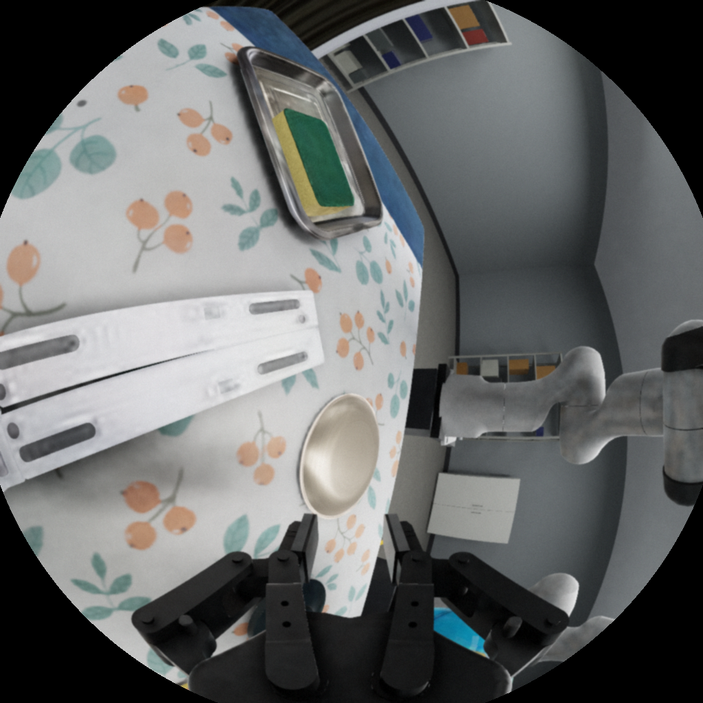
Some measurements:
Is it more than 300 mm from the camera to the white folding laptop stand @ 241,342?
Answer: No
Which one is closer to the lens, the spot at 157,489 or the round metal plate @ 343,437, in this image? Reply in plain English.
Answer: Between the spot at 157,489 and the round metal plate @ 343,437, the one closer to the camera is the spot at 157,489.
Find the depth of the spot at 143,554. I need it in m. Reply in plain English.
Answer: From where the picture was taken, the spot at 143,554 is about 0.083 m away.
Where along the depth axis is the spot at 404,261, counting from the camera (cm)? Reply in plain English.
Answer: The camera is separated from the spot at 404,261 by 42.3 cm.
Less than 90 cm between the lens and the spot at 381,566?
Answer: Yes
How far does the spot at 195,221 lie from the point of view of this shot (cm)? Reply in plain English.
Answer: The depth of the spot at 195,221 is 13.2 cm.
